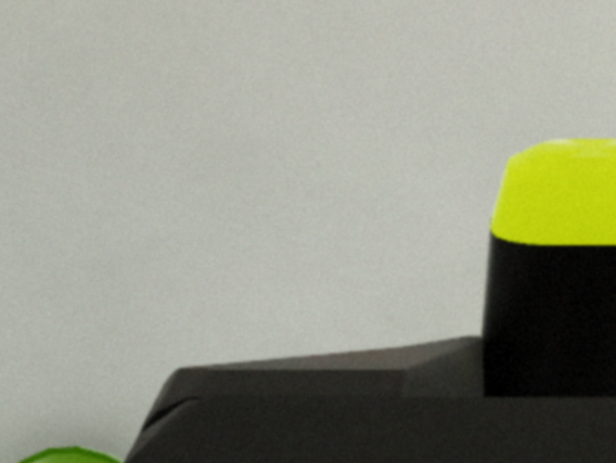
### The surface at (220, 390) vs the surface at (531, 350): is the first one nearer the camera?
Yes

### The surface at (211, 377) vs the surface at (494, 387): is the first one nearer the camera?
Yes

### The surface at (602, 240) vs the surface at (178, 401): is the first one nearer the camera?
No

### distance from the surface at (178, 401) to the surface at (211, 377)?
About 4 millimeters

### Camera-to-surface at (220, 416) range?
About 132 millimeters

### How far is the surface at (220, 416) to the surface at (602, 240)?
About 70 millimeters

